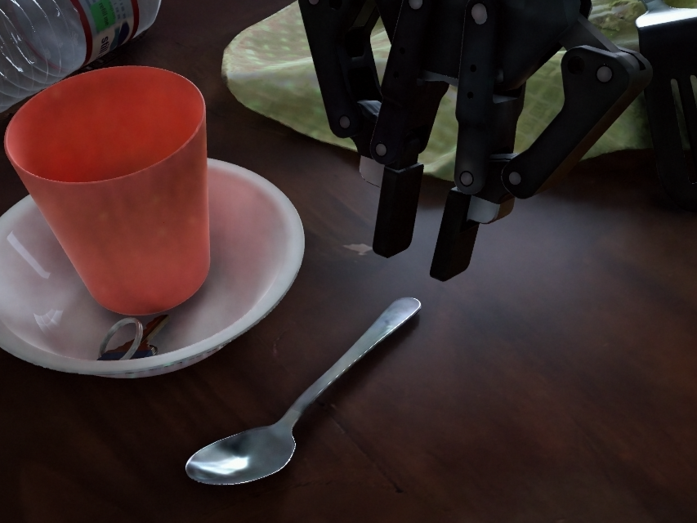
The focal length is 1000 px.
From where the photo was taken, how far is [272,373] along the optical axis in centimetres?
40.5

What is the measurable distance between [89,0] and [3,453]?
28.5cm

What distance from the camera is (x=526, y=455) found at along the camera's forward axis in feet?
1.211

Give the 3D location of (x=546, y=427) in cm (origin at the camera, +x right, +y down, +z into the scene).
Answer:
(7.5, 6.3, 37.9)

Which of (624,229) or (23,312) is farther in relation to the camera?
(624,229)

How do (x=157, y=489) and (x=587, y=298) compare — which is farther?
(x=587, y=298)

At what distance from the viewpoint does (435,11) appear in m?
0.352

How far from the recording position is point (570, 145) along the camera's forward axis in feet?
1.098

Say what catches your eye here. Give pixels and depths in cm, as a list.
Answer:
- orange cup (113, 164): 43.9 cm
- key (134, 351): 38.2 cm
- silver spoon (256, 456): 37.1 cm

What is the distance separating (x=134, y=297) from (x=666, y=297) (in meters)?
0.228

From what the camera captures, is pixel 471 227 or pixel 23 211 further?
pixel 23 211

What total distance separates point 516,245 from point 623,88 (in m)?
0.149

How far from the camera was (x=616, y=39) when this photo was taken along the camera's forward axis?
55.8cm

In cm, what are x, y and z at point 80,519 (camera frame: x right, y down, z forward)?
(-9.5, 9.2, 35.5)

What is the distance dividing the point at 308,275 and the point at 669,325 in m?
0.158

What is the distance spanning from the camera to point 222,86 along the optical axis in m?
0.577

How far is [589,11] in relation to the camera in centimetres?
33.9

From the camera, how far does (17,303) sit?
41.5 cm
